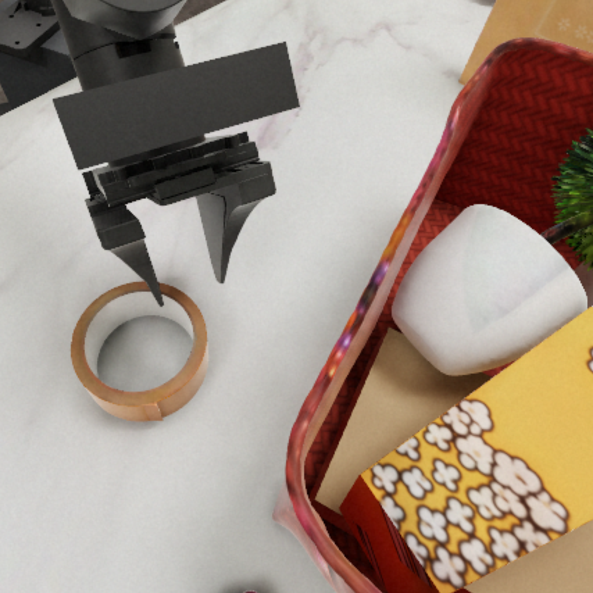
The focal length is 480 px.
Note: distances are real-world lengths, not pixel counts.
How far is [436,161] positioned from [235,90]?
135 mm

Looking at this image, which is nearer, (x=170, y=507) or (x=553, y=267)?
(x=553, y=267)

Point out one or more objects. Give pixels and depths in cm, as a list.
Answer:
- orange patterned box (413, 527): 21.6 cm
- orange tape roll (128, 306): 36.0 cm

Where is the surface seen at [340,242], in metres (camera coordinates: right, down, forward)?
(0.039, -0.050, 0.442)

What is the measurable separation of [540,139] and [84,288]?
0.385 meters

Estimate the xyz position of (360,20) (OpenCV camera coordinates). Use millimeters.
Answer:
(82, -361, 619)

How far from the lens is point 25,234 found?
0.404m

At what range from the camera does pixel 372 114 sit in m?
0.532

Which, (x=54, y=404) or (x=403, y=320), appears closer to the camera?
(x=403, y=320)

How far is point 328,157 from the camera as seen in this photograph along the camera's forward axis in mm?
492

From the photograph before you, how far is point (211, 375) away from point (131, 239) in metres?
0.169

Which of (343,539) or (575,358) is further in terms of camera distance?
(343,539)

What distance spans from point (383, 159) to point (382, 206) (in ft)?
0.209

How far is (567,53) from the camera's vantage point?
33.9 centimetres

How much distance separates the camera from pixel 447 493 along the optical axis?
0.737 feet

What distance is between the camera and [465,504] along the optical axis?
22.2cm

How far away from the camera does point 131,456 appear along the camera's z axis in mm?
331

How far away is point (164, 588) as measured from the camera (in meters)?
0.299
